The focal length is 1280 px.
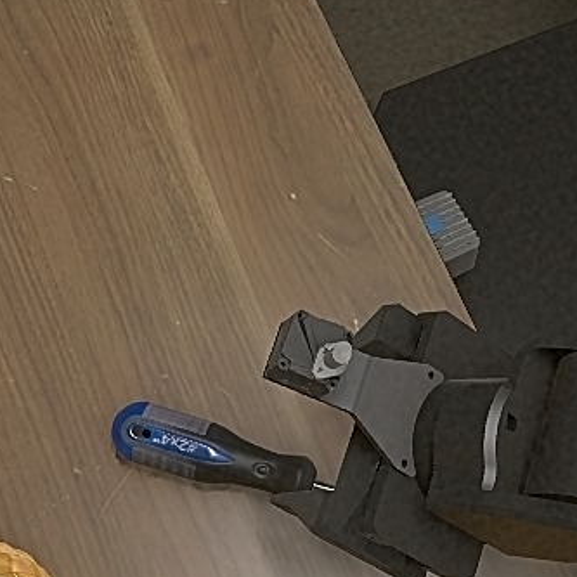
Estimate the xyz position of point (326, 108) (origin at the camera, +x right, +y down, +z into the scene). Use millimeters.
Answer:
(23, -112, 804)

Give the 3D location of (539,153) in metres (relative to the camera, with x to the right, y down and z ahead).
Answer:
(0.280, -0.152, 1.485)

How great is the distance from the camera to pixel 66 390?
73.4 cm

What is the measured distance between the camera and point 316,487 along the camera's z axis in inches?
27.18

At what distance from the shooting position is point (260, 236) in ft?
2.526

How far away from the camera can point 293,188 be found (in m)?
0.782

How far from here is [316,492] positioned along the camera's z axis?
56.1cm

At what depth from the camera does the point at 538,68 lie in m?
1.530

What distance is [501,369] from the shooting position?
58.1 centimetres

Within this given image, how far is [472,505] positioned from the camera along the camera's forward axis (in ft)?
1.632

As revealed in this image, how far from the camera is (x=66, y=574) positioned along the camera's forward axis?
691 mm
